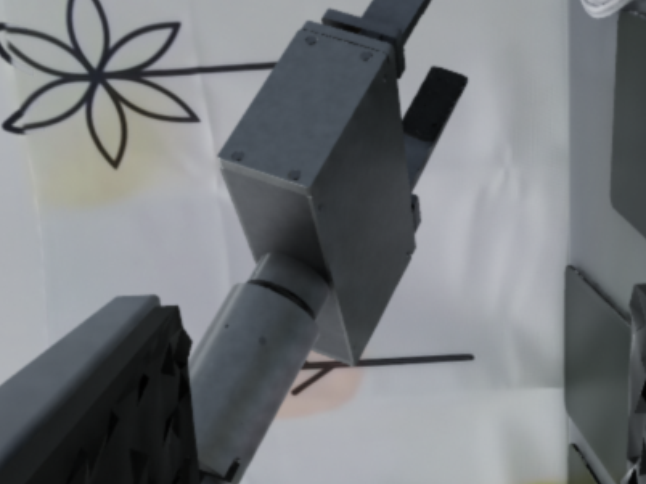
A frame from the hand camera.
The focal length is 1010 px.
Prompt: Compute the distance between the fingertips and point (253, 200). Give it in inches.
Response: 13.9 inches

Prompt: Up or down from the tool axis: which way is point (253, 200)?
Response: down

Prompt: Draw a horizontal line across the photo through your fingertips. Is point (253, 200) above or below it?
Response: above

